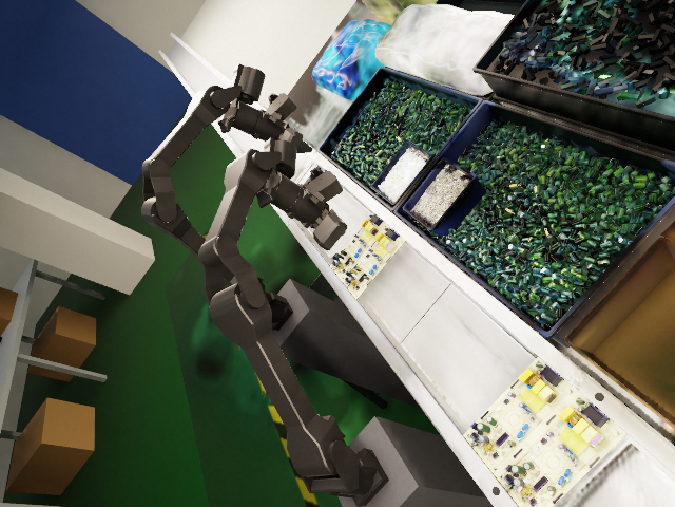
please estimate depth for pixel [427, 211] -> approx. 84.3 centimeters
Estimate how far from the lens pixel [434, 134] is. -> approx. 95.3 centimeters
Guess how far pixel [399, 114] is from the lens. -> approx. 107.0 centimeters
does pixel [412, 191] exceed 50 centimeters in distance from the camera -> yep
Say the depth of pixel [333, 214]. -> approx. 83.1 centimeters
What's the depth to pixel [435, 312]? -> approx. 79.1 centimeters
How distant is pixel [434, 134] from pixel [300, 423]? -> approx. 64.1 centimeters
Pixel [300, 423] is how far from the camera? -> approx. 65.3 centimeters
